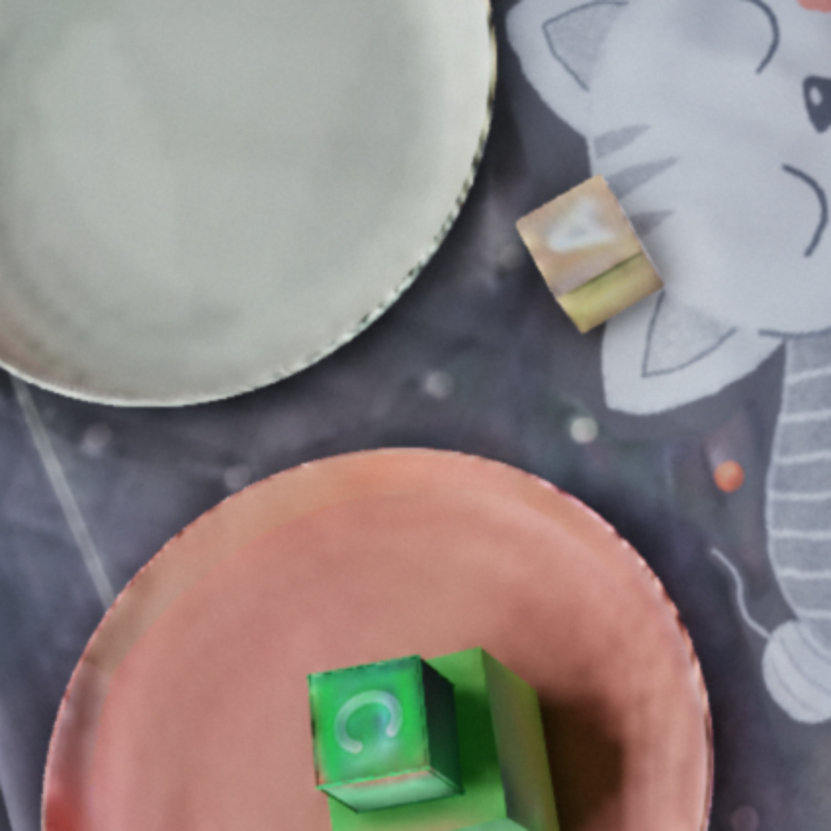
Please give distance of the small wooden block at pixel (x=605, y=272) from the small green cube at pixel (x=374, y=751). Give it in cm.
approx. 17.0 centimetres
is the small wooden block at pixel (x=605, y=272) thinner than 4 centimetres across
yes
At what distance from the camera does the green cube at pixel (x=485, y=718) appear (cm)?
approx. 86.1 centimetres
